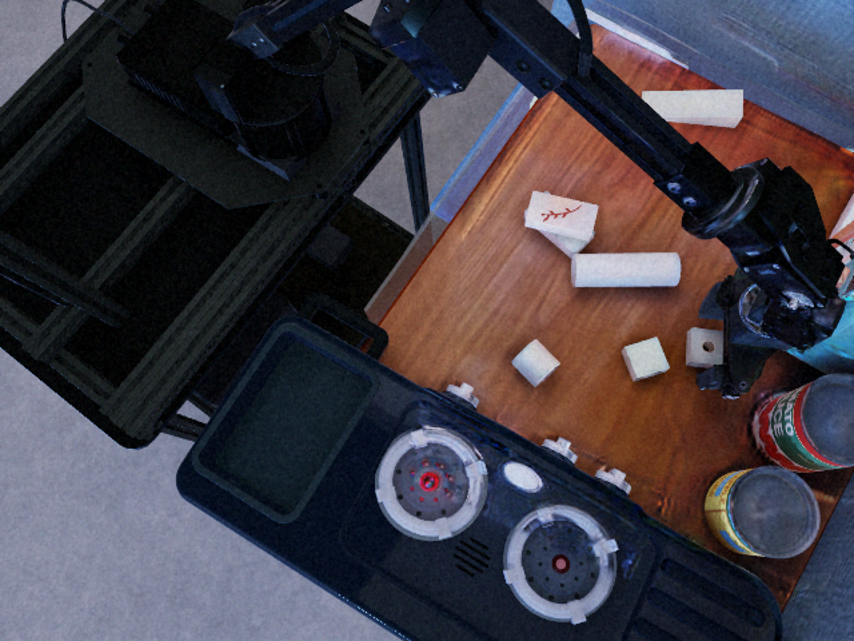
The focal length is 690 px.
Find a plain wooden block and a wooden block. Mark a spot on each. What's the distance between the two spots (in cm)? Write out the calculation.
Plain wooden block: pixel (637, 359), depth ≈ 59.2 cm
Wooden block: pixel (538, 214), depth ≈ 61.9 cm
Offset in the image plane ≈ 15.2 cm
Depth offset = 61.9 - 59.2 = 2.7 cm
Total distance = √(offset in the image plane² + depth offset²) = √(15.2² + 2.7²) = 15.4 cm
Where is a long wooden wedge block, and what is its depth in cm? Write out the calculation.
Location: (690, 108)
Edges: (692, 90), (692, 124)
Span in the image = 124 - 90 = 34 px
Physical span ≈ 3.3 cm
Depth = focal length × physical span / span in the image = 690 × 3.3 / 34 = 67.0 cm
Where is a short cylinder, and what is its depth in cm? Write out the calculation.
Location: (535, 359)
Edges: (523, 349), (547, 376)
Span in the image = √((547 - 523)² + (376 - 349)²) = 36 px
Physical span ≈ 3.1 cm
Depth = focal length × physical span / span in the image = 690 × 3.1 / 36 = 59.4 cm
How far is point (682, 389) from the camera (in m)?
0.599
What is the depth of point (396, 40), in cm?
33.8
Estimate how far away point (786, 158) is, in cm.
65.4
